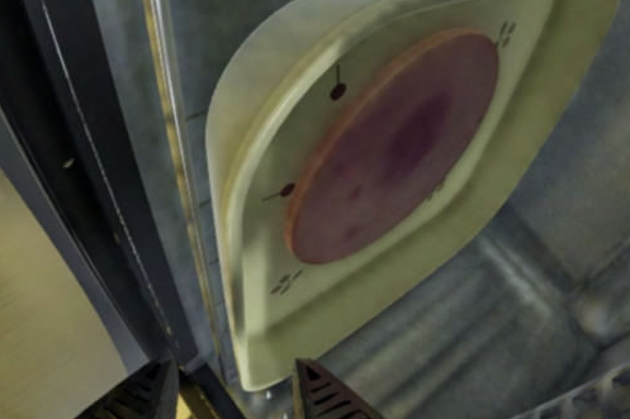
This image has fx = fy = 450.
the pink round ham slice located at <346, 217> L-R distance from jaws (metres; positive means right): +0.03
the point at <299, 247> left or right of hand: right
fingers to the pink round ham slice located at <346, 217> forward along the gripper's axis (metres): 0.05
the point at <91, 95> distance along gripper axis (metres): 0.02
remaining stroke from the fingertips to the point at <299, 247> (metres): 0.04
the point at <121, 120> lateral displacement from the gripper axis (metres; positive means right): -0.02
